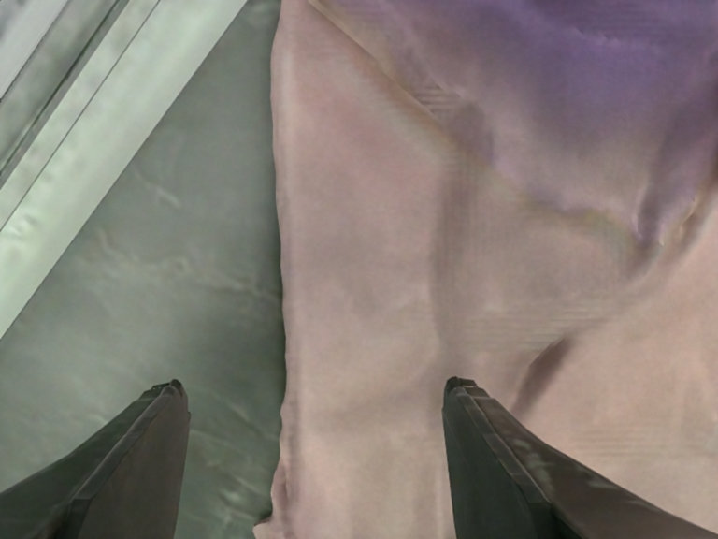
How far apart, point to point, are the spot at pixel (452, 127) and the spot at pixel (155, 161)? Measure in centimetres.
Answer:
8
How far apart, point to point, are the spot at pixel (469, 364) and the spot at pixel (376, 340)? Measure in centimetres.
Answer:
3
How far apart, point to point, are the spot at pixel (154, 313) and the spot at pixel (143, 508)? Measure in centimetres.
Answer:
9
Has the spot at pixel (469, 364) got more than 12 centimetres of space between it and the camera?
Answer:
yes
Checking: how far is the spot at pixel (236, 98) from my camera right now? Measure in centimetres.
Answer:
19
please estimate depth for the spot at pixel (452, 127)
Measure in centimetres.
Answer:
18
